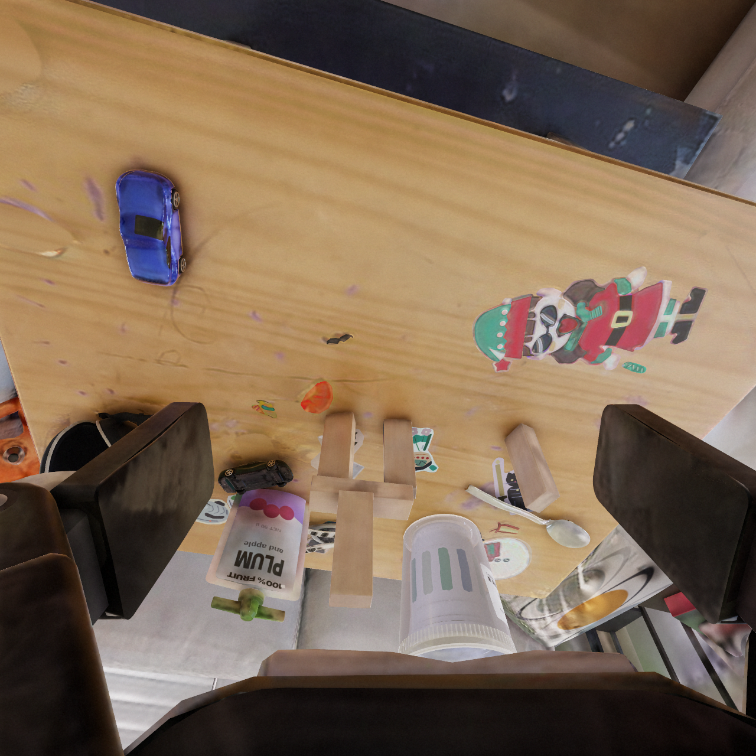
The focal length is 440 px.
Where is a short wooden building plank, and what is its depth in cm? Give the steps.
Position in the image: (360, 536)
Opposite edges: (350, 607), (357, 491)
Apparent size = √((357 − 350)² + (607 − 491)²) = 116 px
Real size ≈ 7.6 cm
Depth = focal length × real size ÷ apparent size = 440 × 7.6 ÷ 116 = 28.8 cm
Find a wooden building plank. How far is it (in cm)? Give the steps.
Position in the image: (535, 473)
Opposite edges: (515, 474), (546, 461)
Apparent size = √((546 − 515)² + (474 − 461)²) = 34 px
Real size ≈ 2.8 cm
Depth = focal length × real size ÷ apparent size = 440 × 2.8 ÷ 34 = 36.2 cm
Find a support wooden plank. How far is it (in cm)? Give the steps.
Position in the image: (398, 439)
Opposite edges: (383, 459), (414, 458)
Apparent size = √((414 − 383)² + (459 − 458)²) = 31 px
Real size ≈ 2.5 cm
Depth = focal length × real size ÷ apparent size = 440 × 2.5 ÷ 31 = 35.5 cm
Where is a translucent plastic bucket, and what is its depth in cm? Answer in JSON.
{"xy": [459, 601], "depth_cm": 39.3}
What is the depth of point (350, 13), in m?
0.636
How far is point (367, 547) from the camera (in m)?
0.277
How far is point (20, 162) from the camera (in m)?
0.267
